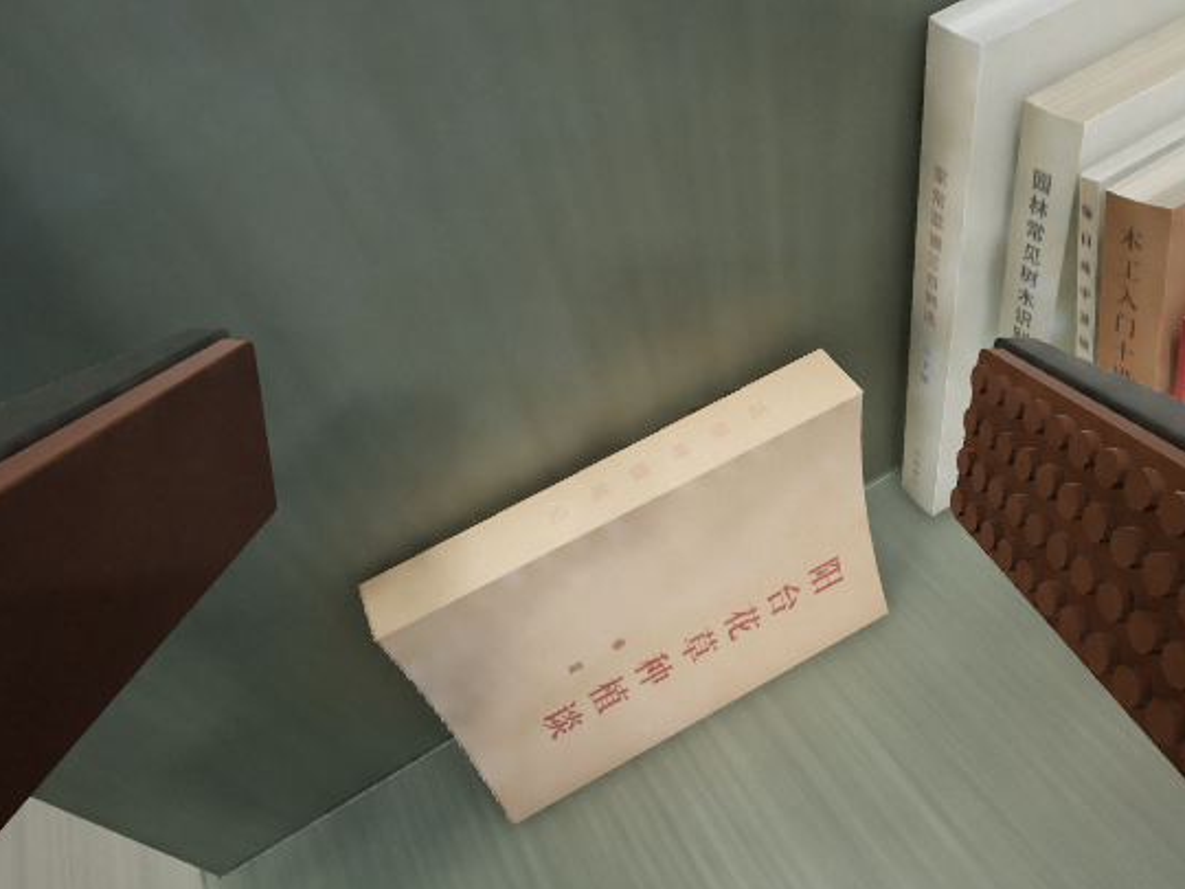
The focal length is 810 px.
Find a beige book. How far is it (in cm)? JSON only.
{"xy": [527, 668], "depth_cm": 34.0}
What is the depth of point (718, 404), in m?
0.331
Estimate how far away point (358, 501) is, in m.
0.285
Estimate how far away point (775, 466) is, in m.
0.332
